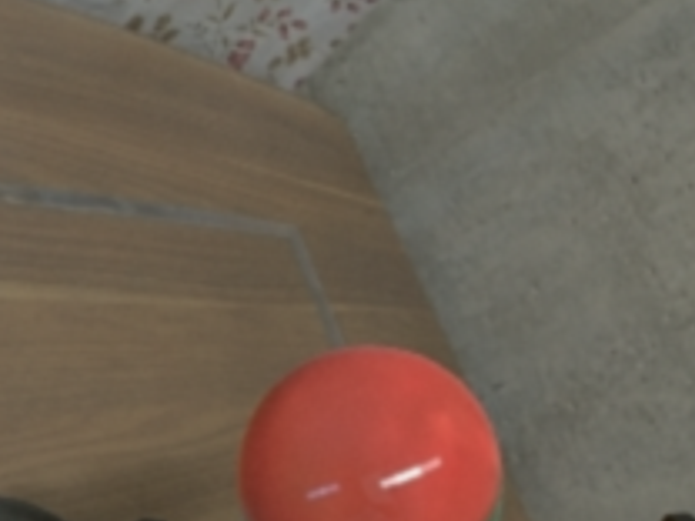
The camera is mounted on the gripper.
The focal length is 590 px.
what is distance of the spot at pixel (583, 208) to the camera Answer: 67.0 centimeters
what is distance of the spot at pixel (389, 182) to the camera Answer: 84.2 centimeters
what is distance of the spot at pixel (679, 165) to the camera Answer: 60.2 centimeters
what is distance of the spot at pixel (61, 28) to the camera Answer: 52.2 centimeters
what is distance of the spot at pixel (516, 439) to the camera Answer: 69.0 centimeters
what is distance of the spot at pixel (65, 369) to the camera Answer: 35.2 centimeters
